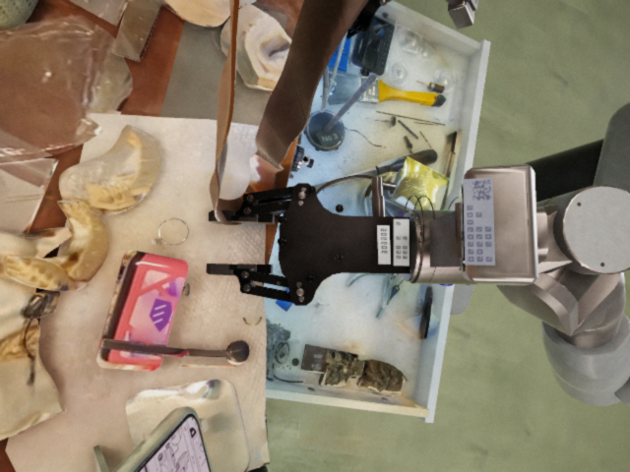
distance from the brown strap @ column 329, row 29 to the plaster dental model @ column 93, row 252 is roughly 25 cm
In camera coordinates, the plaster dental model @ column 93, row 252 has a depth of 26 cm.
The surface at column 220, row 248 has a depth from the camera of 30 cm.
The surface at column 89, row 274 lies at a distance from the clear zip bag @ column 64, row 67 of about 16 cm.
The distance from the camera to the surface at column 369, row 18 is 53 cm.
